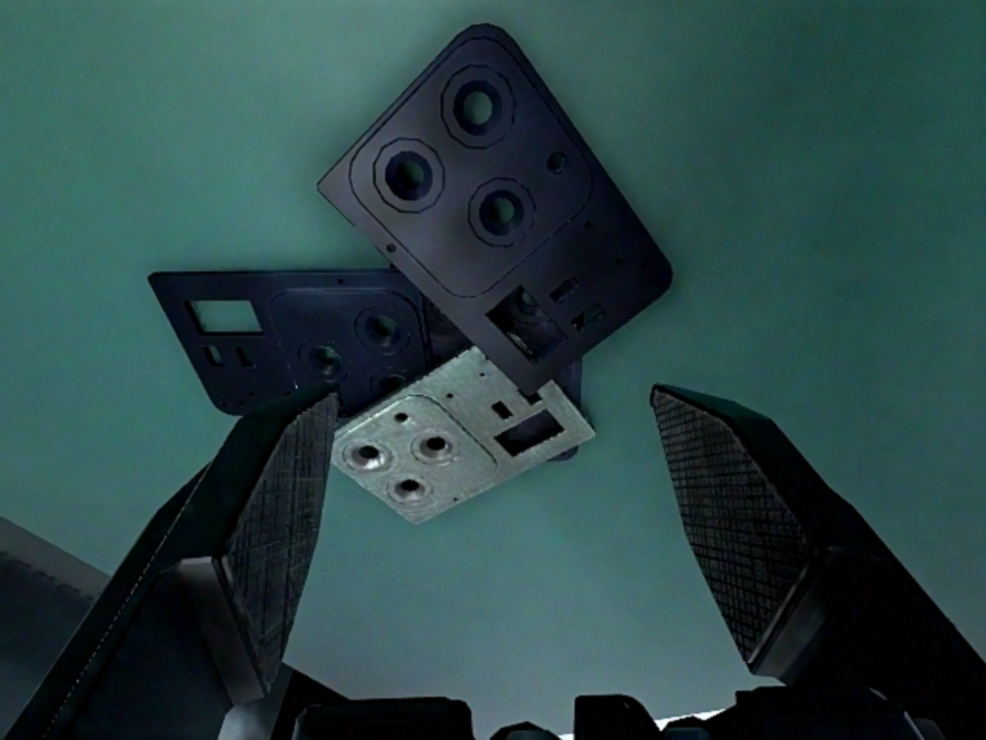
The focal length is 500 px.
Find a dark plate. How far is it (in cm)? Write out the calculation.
Location: (462, 174)
Endpoints: (398, 97), (624, 323)
Size in the image = sqrt((624 - 398)**2 + (323 - 97)**2) = 320 px
Actual size ~ 7.4 cm
Depth = focal length * actual size / size in the image = 500 * 7.4 / 320 = 11.6 cm
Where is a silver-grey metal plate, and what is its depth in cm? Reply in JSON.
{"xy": [464, 396], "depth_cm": 14.5}
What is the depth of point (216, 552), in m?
0.054
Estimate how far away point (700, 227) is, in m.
0.122
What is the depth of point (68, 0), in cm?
10.0
